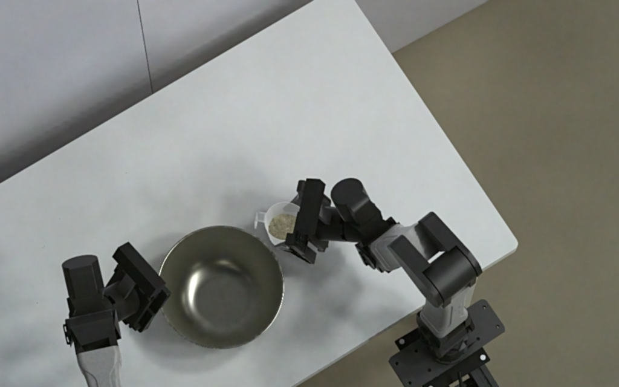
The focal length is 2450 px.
Compute the depth of the metal container at pixel (245, 280) in camera coordinates. I need it in meters. Just the number. -> 4.22
Checking: how far is the spot at (323, 291) from my camera right now? I need it in meters. Just the number. -> 4.22
Find the distance between the spot at (263, 340) and the metal container at pixel (245, 280). I need it in meters. Just the number. -> 0.11
What distance separates the spot at (26, 364) from the spot at (245, 19)? I need it in meters. Just the number. -> 0.74
How far from the spot at (71, 14) is the spot at (323, 291)? I need it in meters. Just the number. -> 0.67
What distance is there between the spot at (249, 159) and the spot at (236, 20)? I need it in meters. Just the number. -> 0.27
distance from camera to the spot at (26, 364)? I need it in meters. Just the number. -> 4.18
Report the depth value at the spot at (71, 14). I need it in meters. Just the number. -> 3.93
